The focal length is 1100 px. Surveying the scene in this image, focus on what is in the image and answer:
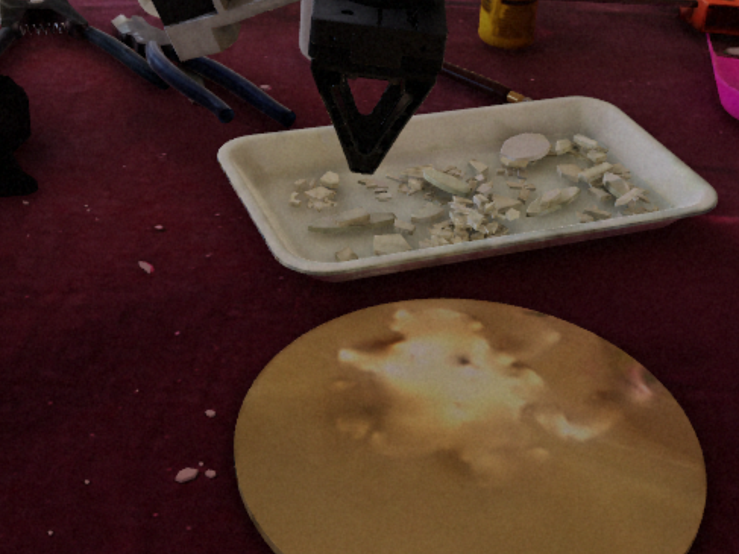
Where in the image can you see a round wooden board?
[474,484]

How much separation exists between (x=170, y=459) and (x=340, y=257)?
16.1 centimetres

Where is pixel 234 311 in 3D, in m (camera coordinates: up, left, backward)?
(-0.017, 0.068, -0.558)

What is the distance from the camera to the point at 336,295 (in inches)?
22.61

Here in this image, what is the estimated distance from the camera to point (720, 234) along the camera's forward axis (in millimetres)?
646

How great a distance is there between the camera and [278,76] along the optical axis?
0.787 m

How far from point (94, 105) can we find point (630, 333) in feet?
1.268

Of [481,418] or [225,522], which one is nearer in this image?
[225,522]

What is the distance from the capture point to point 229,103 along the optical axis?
747 millimetres

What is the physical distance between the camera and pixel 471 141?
2.313 ft

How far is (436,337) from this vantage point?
54.0 cm

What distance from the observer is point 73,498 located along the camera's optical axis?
17.78 inches

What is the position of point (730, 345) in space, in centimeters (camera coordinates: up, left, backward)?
(-3.5, -18.7, -55.7)

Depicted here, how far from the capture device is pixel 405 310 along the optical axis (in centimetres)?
55.7

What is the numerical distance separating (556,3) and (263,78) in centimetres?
30.6

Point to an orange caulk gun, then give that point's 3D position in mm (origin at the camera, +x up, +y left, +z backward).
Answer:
(709, 15), at (223, -290, -913)

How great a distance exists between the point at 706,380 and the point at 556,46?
41.0 centimetres

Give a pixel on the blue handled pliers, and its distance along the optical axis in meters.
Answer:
[226, 78], 0.748 meters

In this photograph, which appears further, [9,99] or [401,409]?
[9,99]

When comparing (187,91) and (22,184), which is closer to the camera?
(22,184)
